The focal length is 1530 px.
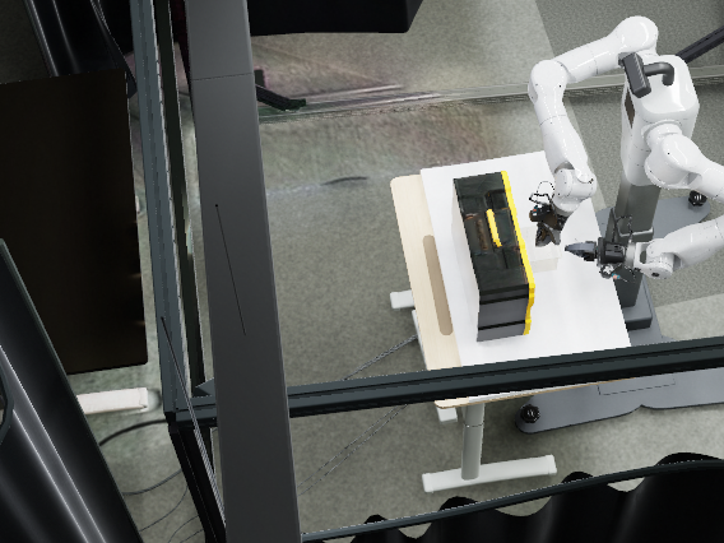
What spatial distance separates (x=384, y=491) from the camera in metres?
5.05

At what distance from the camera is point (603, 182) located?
5.62 m

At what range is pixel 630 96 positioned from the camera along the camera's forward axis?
167.00 inches

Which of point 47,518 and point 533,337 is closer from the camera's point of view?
point 47,518

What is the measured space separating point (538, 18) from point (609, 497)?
12.274 ft

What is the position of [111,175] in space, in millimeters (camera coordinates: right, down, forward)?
(-786, -302, 4802)

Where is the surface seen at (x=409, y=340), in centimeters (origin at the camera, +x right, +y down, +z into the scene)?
(16.6, 24.1, 530.0)

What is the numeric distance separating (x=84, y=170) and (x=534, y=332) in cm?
150.3

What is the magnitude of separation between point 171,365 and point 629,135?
1770mm

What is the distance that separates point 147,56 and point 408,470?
2.06 m

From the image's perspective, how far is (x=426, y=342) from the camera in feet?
14.75

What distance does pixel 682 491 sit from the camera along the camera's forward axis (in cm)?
266.1

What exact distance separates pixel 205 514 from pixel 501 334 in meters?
1.26

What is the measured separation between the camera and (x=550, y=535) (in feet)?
8.98

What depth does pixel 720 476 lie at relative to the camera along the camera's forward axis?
100.88 inches

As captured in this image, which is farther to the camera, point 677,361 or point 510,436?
point 510,436

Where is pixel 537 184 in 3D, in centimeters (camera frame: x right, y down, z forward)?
(54.1, -27.0, 472.7)

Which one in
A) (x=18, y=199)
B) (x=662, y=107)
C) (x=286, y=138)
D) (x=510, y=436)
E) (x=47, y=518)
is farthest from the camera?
(x=286, y=138)

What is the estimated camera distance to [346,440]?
5.15m

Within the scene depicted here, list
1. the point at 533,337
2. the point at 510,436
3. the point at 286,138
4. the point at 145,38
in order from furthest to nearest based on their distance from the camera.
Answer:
the point at 286,138 > the point at 510,436 > the point at 533,337 > the point at 145,38

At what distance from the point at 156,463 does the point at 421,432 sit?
35.26 inches

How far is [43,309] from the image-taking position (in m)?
4.57
